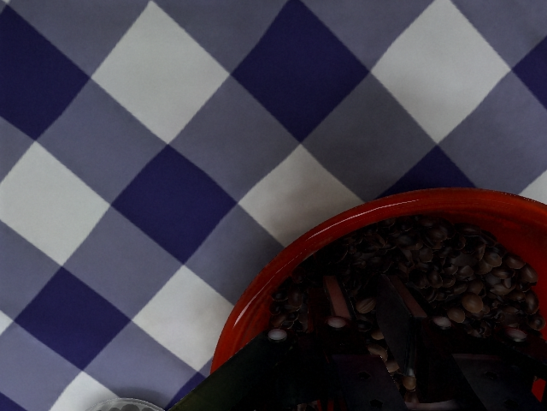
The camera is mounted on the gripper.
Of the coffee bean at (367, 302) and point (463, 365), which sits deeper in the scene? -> The coffee bean at (367, 302) is more distant.
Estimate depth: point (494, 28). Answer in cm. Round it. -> Roughly 17 cm from the viewpoint.
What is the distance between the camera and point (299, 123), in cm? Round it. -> Point (299, 123) sits about 18 cm away.
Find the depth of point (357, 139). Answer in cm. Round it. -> Looks like 18 cm.
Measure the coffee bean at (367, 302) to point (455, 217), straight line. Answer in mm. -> That's roughly 49 mm.
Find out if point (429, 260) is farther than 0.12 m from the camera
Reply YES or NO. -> YES
